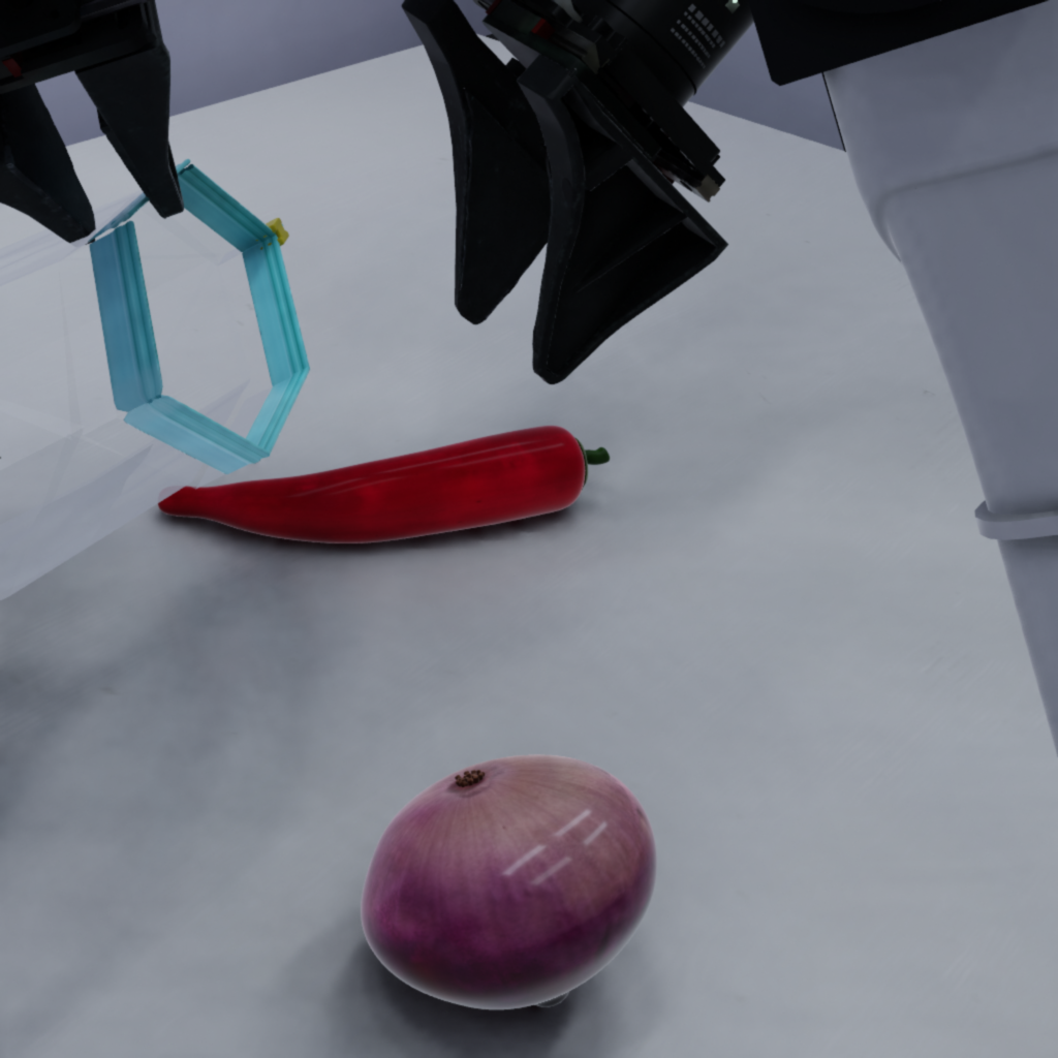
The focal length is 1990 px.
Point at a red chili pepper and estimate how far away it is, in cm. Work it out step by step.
Pixel: (461, 475)
Endpoints: (224, 524), (609, 459)
Apparent size = √((609 - 224)² + (524 - 459)²) = 390 px
Physical size ≈ 15.6 cm
Depth = focal length · physical size / apparent size = 1990 · 15.6 / 390 = 79.6 cm
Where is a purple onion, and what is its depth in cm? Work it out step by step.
Pixel: (520, 841)
Endpoints: (364, 881), (656, 881)
Apparent size = 656 - 364 = 292 px
Physical size ≈ 7.6 cm
Depth = focal length · physical size / apparent size = 1990 · 7.6 / 292 = 51.8 cm
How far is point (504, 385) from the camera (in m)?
0.876
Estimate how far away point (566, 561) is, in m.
0.751
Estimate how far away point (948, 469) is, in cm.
85.9
